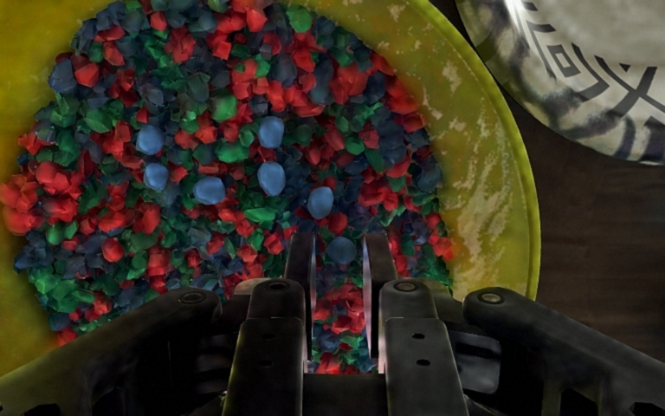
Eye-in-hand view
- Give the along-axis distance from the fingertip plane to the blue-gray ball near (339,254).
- Close to 0.5 centimetres.
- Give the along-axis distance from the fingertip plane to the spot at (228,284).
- Close to 1.4 centimetres.
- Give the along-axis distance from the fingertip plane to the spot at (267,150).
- Close to 1.2 centimetres.
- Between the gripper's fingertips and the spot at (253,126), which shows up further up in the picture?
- In the picture, the spot at (253,126) appears further up.
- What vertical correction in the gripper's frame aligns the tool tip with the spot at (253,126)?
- For the arm to point straight at the spot at (253,126), its up/down shift in the end effector's frame is 4.1 centimetres up.
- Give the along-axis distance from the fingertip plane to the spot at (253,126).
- Close to 0.7 centimetres.
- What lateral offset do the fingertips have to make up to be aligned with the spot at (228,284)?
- Around 3.6 centimetres to the left.
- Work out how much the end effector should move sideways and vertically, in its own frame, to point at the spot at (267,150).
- The gripper should go 2.2 centimetres to the left and 3.3 centimetres up.
